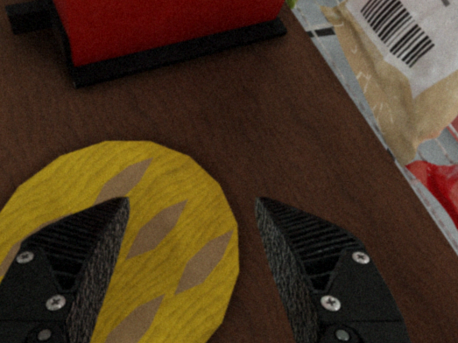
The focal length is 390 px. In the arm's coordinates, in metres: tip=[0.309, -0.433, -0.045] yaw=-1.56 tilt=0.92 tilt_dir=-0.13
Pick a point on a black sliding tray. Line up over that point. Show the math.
Black sliding tray: at (39, 11)
Spot straight below the gripper: (178, 221)
Error right in the image ≈ -0.096 m
Error up in the image ≈ 0.127 m
Image right, in the arm's axes = (cos(yaw), sin(yaw)) = (cos(-1.56), sin(-1.56)) = (0.011, -1.000)
Image up, in the arm's axes = (-sin(yaw), cos(yaw)) = (1.000, 0.011)
Move = error right × image right + error up × image up = -0.096 × (0.011, -1.000) + 0.127 × (1.000, 0.011) = (0.126, 0.097) m
Goal = tip + move = (0.309, -0.433) + (0.126, 0.097) = (0.435, -0.336) m
Length of the move = √(0.126² + 0.097²) = 0.159 m
Lined up before the move (within 0.02 m)? 0.159 ≥ 0.02, so no
